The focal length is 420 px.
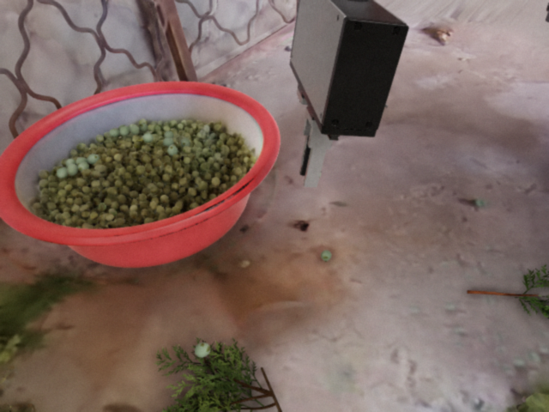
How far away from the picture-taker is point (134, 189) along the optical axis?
1.764 ft

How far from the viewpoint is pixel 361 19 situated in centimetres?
27.4

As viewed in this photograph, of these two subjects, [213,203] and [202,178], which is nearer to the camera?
[213,203]

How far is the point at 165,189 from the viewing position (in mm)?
528

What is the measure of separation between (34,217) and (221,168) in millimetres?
236

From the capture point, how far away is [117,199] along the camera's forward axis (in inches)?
20.71

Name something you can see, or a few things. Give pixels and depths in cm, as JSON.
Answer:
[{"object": "metal gate", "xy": [247, 58], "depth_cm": 103.8}, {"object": "red bowl", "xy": [160, 245], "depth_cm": 49.6}, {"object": "green branch", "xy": [208, 402], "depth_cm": 38.8}]

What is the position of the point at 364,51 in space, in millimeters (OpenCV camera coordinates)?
(60, -104, 284)

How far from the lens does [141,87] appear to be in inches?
27.68

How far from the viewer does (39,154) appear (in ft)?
1.995

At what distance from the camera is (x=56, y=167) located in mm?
612

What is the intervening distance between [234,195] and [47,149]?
33.1 centimetres

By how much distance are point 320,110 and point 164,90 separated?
1.474 ft

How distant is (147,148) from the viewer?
583 mm

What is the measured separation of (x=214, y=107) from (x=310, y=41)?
0.362 meters

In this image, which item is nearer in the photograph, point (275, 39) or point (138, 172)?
point (138, 172)

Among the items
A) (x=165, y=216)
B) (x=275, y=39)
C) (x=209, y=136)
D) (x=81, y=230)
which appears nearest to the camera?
(x=81, y=230)

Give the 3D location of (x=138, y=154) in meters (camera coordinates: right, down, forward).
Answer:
(-0.176, -0.066, 0.550)
